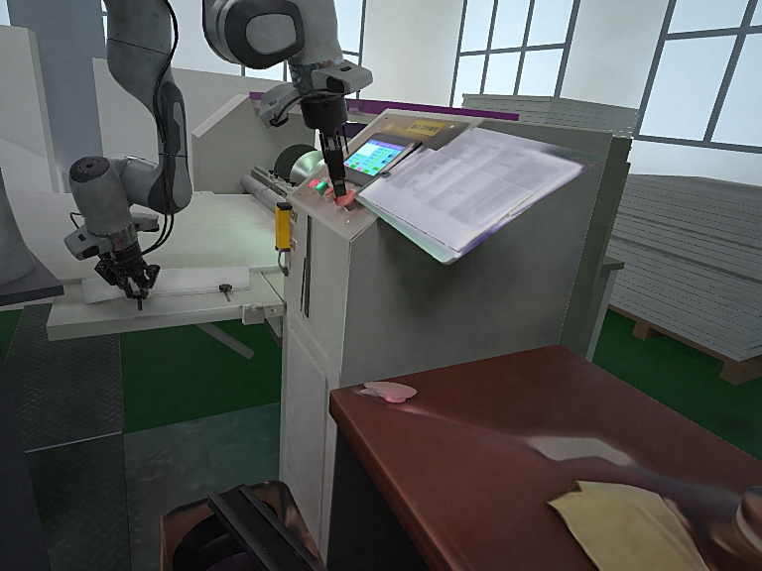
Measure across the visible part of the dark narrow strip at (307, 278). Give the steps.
Physical size ≈ 23.1 cm
Edge pixels: (306, 316), (310, 216)
Apparent size = √((310 − 306)² + (316 − 216)²) = 100 px
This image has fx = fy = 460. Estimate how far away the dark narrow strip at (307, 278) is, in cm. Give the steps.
Distance from the camera = focal length × physical size ÷ apparent size = 460 × 23.1 ÷ 100 = 106.3 cm
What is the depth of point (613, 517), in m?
0.66
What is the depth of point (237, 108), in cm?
237.2
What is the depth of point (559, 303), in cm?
114.9
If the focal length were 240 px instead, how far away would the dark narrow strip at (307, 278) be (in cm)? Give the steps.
Distance from the camera = focal length × physical size ÷ apparent size = 240 × 23.1 ÷ 100 = 55.4 cm
